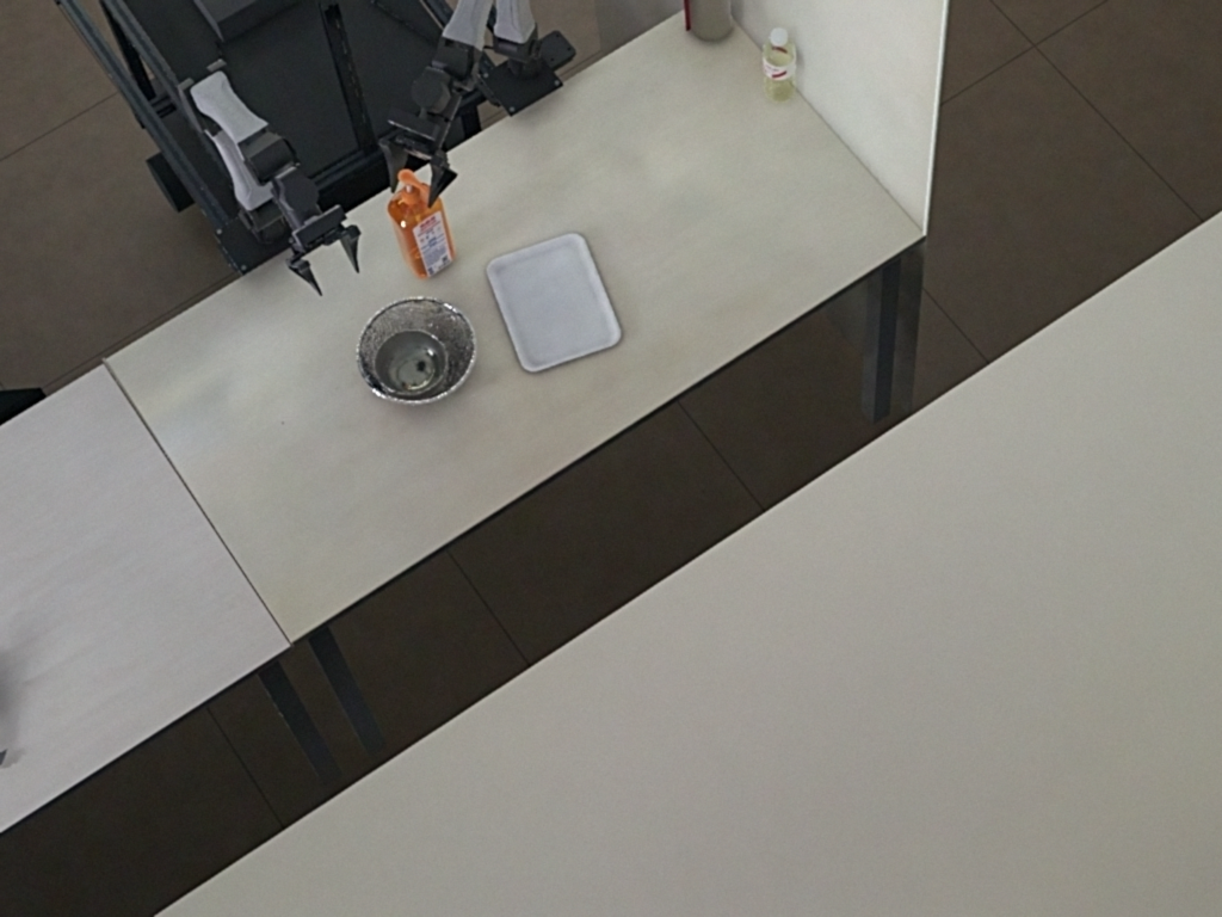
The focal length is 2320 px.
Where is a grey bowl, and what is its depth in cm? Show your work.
Pixel: (402, 374)
Edge pixels: (373, 365), (447, 365)
Size in pixels = 447 - 373 = 74 px
True size ≈ 13.4 cm
Distance from the camera = focal length × true size / size in pixels = 2320 × 13.4 / 74 = 420.1 cm
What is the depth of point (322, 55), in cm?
459.7
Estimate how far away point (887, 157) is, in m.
4.294
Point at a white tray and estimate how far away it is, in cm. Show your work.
Pixel: (559, 308)
Edge pixels: (505, 320), (601, 284)
Size in pixels = √((601 - 505)² + (320 - 284)²) = 103 px
True size ≈ 19.2 cm
Distance from the camera = focal length × true size / size in pixels = 2320 × 19.2 / 103 = 432.5 cm
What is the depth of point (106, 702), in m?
4.059
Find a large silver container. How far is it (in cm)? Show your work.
Pixel: (467, 332)
Edge pixels: (357, 351), (476, 351)
Size in pixels = 476 - 357 = 119 px
True size ≈ 21.8 cm
Distance from the camera = focal length × true size / size in pixels = 2320 × 21.8 / 119 = 425.0 cm
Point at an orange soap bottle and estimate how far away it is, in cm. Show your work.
Pixel: (432, 245)
Edge pixels: (393, 230), (445, 214)
Size in pixels = √((445 - 393)² + (230 - 214)²) = 54 px
True size ≈ 10.1 cm
Distance from the camera = focal length × true size / size in pixels = 2320 × 10.1 / 54 = 433.9 cm
